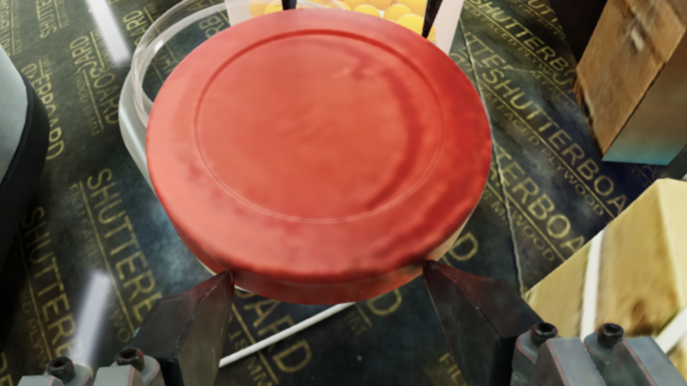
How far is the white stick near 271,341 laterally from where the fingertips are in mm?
Centering the tool tip on the white stick near 271,341 calls for a sideways translation of 39mm to the left.
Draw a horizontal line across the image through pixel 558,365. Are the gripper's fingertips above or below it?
In the image, the gripper's fingertips are above pixel 558,365.
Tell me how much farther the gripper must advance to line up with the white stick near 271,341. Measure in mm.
Along the gripper's pointing direction, the white stick near 271,341 lies ahead of the fingertips by 189mm.
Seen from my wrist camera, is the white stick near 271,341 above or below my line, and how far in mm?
In the eye-in-hand camera, the up/down gap between the gripper's aim and the white stick near 271,341 is 144mm down.
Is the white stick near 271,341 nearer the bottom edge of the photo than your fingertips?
Yes.
